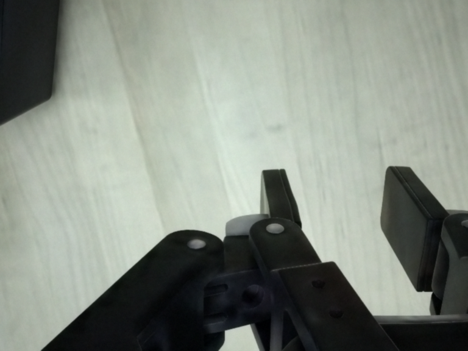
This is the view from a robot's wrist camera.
need to line the fingers up with the spot at (x=71, y=75), which way, left or right?
=> Left
Straight-line distance, gripper fingertips to the spot at (x=378, y=9)? Report lengths in millimetres.
=> 126 millimeters
How far is the spot at (x=11, y=335) from where the fingertips are? Report lengths in millimetres.
=> 276 millimeters
